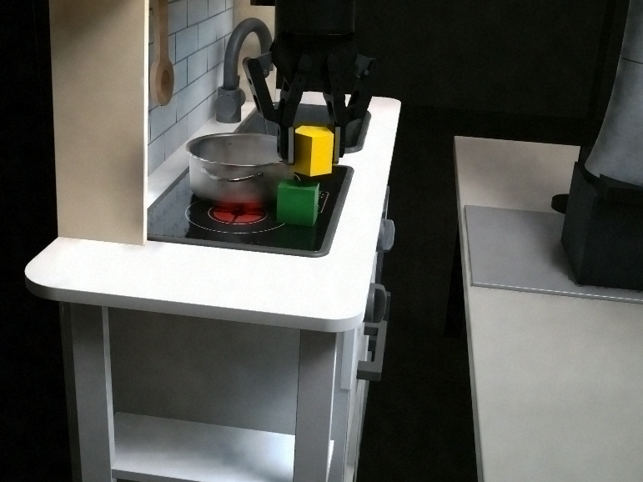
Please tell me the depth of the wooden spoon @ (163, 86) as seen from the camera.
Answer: About 87.9 centimetres from the camera.
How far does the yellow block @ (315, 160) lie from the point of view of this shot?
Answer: About 77.1 centimetres from the camera.
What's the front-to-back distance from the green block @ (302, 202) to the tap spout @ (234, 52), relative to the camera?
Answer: 33.7 centimetres.
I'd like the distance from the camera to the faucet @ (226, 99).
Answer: Somewhere near 113.5 centimetres.
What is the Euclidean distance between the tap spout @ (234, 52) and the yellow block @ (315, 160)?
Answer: 41.8 centimetres or so.
